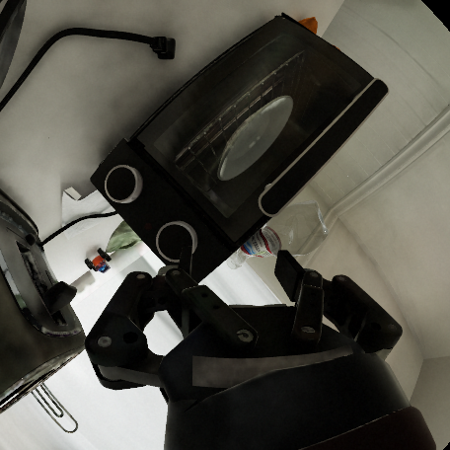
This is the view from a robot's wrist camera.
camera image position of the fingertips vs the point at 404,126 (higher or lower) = lower
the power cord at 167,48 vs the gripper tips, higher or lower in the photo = higher
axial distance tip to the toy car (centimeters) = 25
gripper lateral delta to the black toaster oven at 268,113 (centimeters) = right: 5
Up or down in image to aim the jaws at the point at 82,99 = up
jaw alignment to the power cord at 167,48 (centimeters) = left: 6 and up: 18
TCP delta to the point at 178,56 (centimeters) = left: 5, up: 20 and forward: 11
